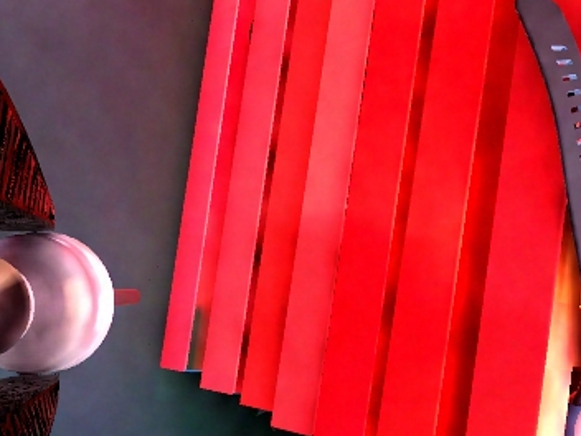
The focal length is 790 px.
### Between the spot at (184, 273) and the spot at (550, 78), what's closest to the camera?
spot at (550, 78)

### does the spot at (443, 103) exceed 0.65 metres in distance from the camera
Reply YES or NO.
NO

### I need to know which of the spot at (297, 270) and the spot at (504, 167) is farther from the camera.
spot at (297, 270)

